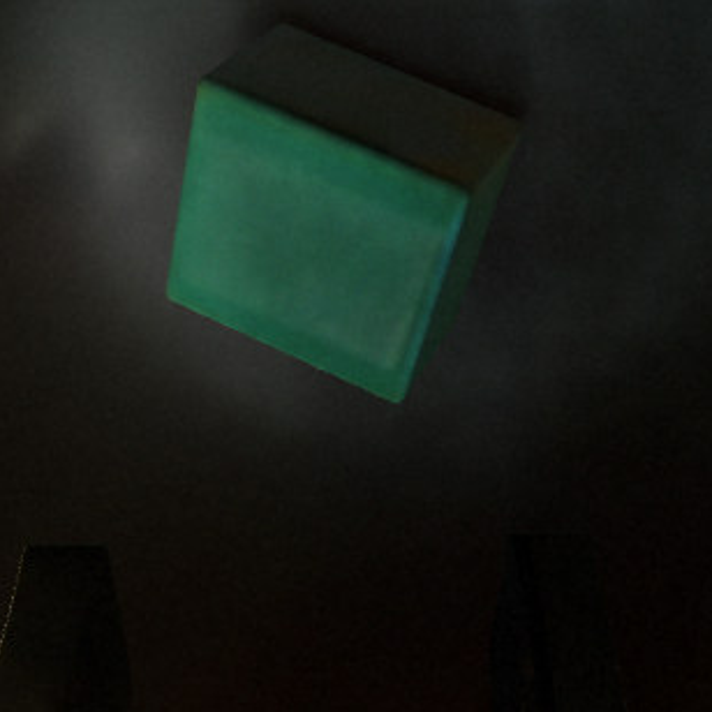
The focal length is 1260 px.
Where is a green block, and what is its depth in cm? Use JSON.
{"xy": [338, 197], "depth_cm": 16.7}
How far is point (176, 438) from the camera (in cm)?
22.3
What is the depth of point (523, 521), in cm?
20.7
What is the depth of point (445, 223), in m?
0.163
